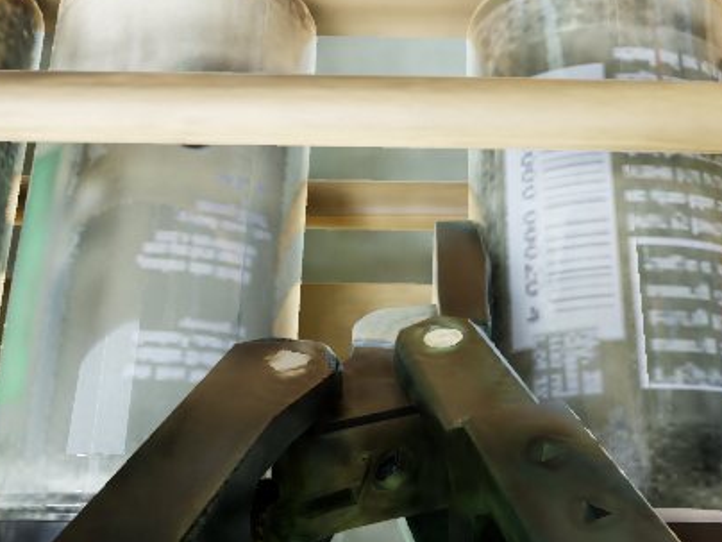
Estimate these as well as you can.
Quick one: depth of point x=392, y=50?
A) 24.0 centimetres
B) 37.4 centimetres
A)

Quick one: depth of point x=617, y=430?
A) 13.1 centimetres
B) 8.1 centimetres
A)

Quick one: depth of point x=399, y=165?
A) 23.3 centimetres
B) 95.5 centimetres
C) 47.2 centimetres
A)

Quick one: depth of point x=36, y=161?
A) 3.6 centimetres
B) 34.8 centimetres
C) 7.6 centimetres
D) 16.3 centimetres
D)

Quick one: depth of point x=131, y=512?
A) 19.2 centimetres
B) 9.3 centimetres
B)

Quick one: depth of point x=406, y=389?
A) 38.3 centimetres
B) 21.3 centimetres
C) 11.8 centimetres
C)

